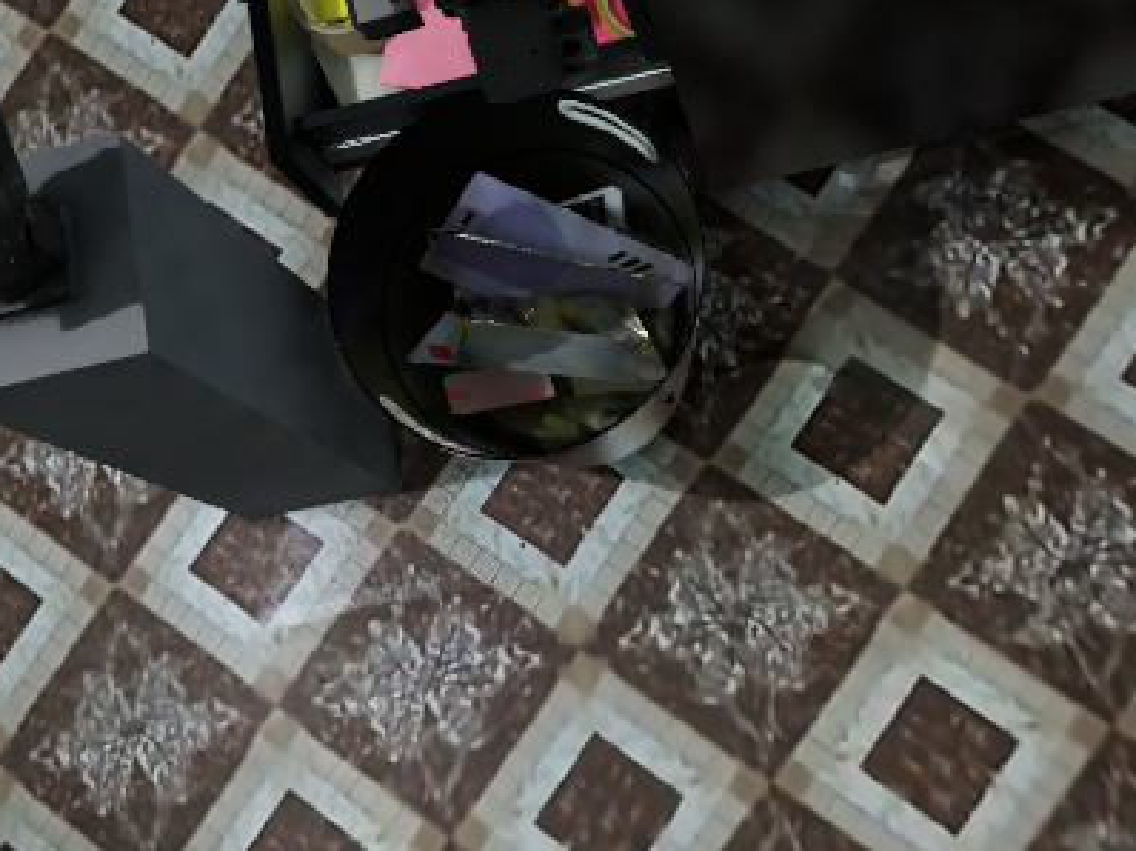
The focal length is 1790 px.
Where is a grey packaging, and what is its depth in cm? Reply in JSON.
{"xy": [509, 346], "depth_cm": 137.3}
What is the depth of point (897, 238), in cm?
152.3
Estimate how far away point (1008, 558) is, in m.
1.461
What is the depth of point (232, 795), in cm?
156.4
